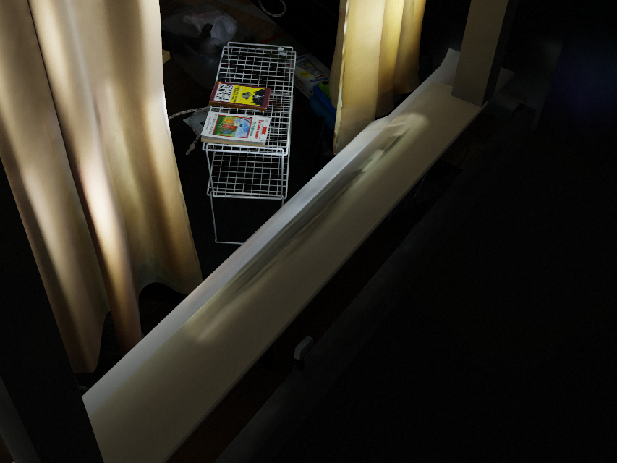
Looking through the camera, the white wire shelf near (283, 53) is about 2.53 metres away.
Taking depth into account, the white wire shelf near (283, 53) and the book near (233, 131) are 0.47 metres apart.
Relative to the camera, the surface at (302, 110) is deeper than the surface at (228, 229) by 0.95 metres.
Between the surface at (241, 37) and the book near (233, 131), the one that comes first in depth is the book near (233, 131).
